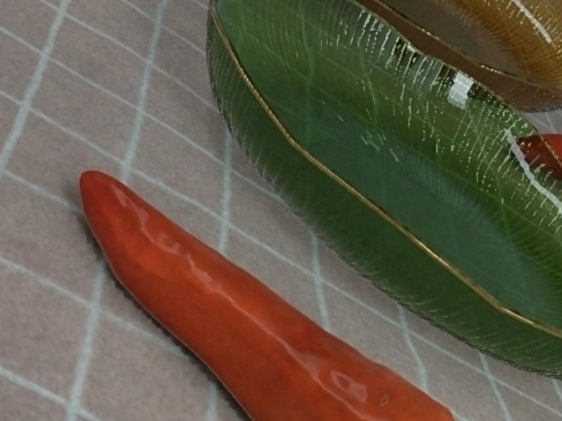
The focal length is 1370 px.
- Guess how far the point at <30, 150> is from the lens. Report lengths in cm.
- 44.1 centimetres
- Guess how far the point at <291, 271> is from the lens. Report lengths in cm.
- 48.4 centimetres
- Guess how far the point at <225, 227> is from the lens. Report lengths in cm.
- 48.1 centimetres
- Guess how far the point at <117, 20> is from the lens. Report lengths in cm.
- 57.6 centimetres
- Guess how far the green plate seen at <432, 187> is from the lens. Report lengths in cm.
- 63.6 centimetres
- Guess how far the orange carrot seen at <265, 340> is from the lens. Report lengths in cm.
- 37.8 centimetres
- Depth estimate for the point at <351, 318>, please. Report lengths in cm.
- 47.7 centimetres
